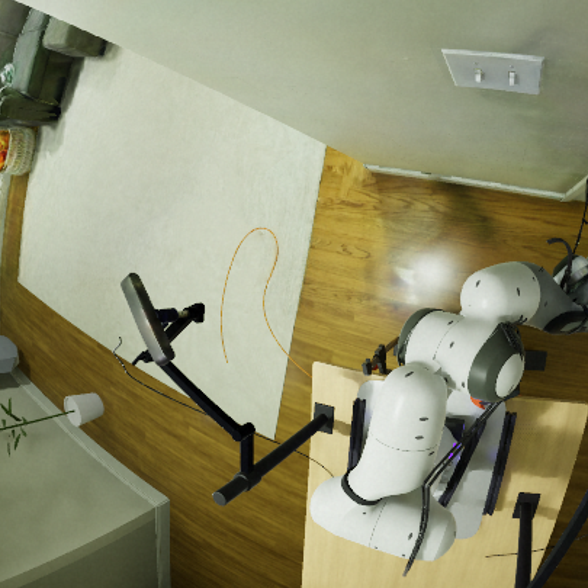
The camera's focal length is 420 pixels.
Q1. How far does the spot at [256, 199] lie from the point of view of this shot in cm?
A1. 220

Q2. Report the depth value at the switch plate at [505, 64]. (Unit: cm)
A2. 40

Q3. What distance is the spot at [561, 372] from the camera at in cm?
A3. 158

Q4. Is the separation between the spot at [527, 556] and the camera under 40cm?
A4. no

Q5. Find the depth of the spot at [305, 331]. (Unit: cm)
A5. 216

